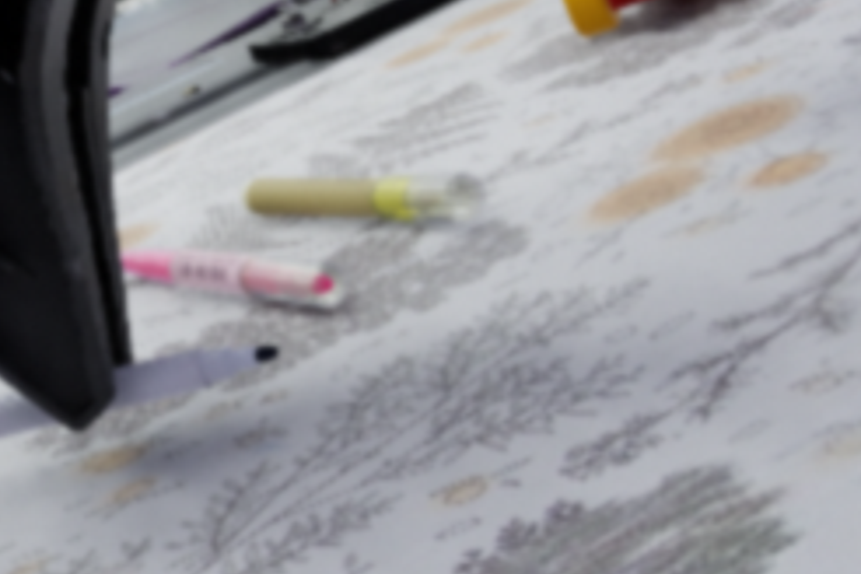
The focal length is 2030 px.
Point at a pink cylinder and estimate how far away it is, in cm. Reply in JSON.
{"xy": [274, 281], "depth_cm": 51.1}
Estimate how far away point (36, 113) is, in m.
0.404
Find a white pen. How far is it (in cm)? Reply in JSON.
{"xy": [176, 369], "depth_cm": 44.3}
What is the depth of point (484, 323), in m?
0.444
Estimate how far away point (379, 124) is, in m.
0.687
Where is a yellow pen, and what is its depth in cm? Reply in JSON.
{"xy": [288, 201], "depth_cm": 59.5}
